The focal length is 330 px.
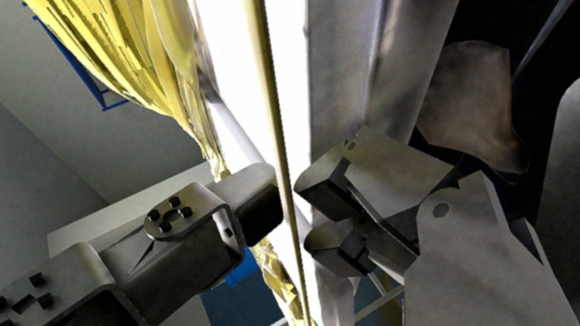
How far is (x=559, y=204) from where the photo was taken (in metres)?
0.47

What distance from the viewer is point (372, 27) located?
4.80 inches

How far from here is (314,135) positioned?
15.7 cm

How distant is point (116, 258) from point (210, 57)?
9.58 inches

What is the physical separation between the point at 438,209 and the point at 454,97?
79.3 centimetres

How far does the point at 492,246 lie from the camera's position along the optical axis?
60 millimetres

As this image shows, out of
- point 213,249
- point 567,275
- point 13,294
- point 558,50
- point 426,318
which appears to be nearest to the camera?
point 426,318

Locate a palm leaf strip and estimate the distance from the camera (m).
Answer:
[172,15], 0.255 m

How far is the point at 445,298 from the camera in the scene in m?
0.06

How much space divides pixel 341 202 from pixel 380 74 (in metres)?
0.06

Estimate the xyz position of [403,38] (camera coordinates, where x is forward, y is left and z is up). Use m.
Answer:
(0.130, -0.045, 0.049)

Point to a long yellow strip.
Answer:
(264, 50)

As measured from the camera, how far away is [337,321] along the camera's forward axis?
0.24 m

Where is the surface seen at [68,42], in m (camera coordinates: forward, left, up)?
(0.538, 0.357, 0.194)

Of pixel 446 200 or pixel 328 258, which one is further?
pixel 328 258

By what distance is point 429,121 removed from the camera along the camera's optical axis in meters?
0.88

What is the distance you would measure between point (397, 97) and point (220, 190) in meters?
0.09

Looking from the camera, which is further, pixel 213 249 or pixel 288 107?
pixel 288 107

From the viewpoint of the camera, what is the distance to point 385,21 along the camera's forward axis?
0.12m
